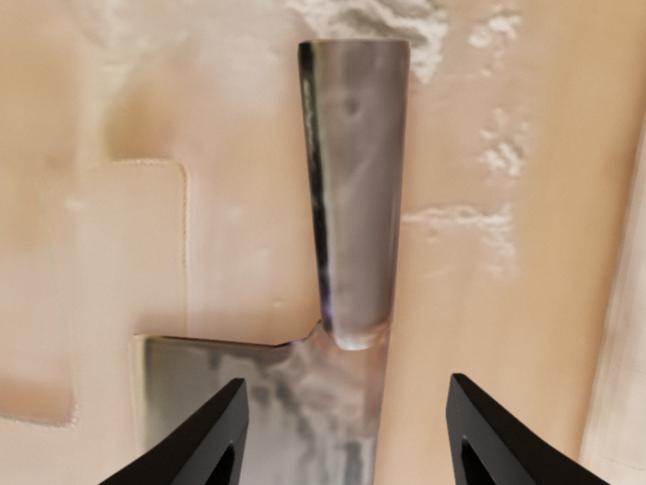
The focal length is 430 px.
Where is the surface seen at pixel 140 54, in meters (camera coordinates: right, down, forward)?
(-0.061, -0.063, 0.148)

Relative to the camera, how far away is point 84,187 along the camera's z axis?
159mm

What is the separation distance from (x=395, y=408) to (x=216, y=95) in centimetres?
13.7

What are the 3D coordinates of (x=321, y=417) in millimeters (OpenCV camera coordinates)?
(0, 68, 167)

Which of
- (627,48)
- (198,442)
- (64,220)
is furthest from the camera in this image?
(64,220)

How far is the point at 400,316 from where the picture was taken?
16.4 cm

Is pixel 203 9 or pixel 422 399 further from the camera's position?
pixel 422 399

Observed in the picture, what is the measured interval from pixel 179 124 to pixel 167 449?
0.366ft

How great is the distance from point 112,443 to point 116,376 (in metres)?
0.032

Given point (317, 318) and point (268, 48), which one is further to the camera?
point (317, 318)

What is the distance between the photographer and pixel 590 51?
0.459 ft

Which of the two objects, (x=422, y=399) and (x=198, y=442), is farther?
(x=422, y=399)

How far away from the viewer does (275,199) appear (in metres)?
0.157

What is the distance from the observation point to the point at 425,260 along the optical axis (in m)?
0.159

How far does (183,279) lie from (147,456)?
98 millimetres

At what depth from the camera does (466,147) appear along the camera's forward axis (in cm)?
14.9

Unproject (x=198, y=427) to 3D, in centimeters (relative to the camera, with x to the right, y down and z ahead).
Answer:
(-2.4, 3.5, 8.2)

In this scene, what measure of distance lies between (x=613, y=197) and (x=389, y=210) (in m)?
0.083

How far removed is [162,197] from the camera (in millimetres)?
159

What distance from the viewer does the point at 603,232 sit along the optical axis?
0.153 metres

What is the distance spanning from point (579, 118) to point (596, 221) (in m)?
0.037

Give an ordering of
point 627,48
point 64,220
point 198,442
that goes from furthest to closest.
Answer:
1. point 64,220
2. point 627,48
3. point 198,442

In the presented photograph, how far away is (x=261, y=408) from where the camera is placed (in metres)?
0.169
